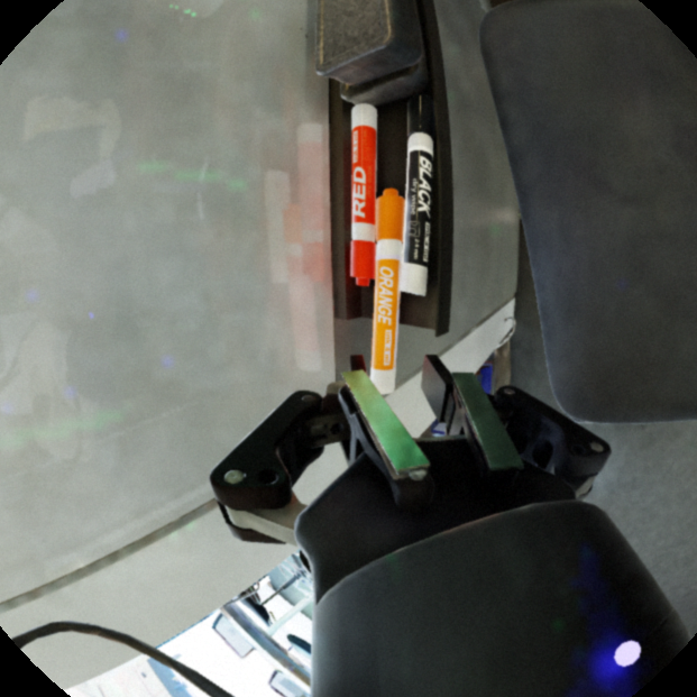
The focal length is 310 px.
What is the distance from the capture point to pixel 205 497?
154 millimetres

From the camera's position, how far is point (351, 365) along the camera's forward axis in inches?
6.11

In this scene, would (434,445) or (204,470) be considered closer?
(434,445)

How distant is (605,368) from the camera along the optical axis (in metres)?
0.22

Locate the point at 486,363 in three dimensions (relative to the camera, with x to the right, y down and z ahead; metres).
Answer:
(0.375, 0.040, 0.785)

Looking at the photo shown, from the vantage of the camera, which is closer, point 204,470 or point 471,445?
point 471,445

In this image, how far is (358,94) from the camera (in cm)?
13.9

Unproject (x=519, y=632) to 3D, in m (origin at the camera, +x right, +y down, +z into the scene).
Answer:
(0.020, 0.034, 0.022)

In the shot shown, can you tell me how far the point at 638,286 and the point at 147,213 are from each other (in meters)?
0.36

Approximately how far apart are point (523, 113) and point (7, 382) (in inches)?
16.49

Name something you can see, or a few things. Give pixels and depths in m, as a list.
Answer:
- black marker [421, 198]: 0.150 m
- red marker [364, 136]: 0.159 m
- orange marker [387, 339]: 0.192 m

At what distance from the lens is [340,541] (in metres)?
0.06

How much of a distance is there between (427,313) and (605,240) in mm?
200

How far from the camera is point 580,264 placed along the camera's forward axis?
8.78 inches

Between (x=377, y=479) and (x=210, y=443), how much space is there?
11.0 cm

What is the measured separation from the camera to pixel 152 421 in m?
0.12

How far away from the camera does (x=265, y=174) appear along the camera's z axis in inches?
5.80
